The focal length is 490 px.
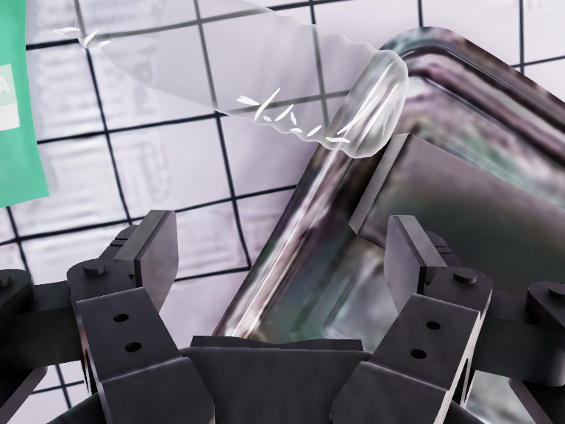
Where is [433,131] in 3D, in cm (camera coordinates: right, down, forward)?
(6.9, -3.7, 22.5)

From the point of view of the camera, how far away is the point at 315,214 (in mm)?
229

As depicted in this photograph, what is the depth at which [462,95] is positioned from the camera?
22.1 centimetres

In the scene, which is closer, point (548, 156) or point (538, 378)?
point (538, 378)

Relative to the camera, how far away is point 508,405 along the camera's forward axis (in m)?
0.244

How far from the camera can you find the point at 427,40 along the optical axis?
0.660 ft

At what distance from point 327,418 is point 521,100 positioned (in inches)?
7.09

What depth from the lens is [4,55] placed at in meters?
0.193

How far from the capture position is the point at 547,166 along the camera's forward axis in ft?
0.745

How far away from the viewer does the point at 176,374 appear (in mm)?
67

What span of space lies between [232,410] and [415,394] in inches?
1.04

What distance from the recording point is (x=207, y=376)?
8.0 centimetres

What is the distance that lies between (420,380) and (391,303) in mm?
172

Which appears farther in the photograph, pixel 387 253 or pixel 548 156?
pixel 548 156

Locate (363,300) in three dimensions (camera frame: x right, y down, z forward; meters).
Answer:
(0.039, 0.042, 0.237)

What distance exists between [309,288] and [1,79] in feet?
0.518

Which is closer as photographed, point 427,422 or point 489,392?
point 427,422
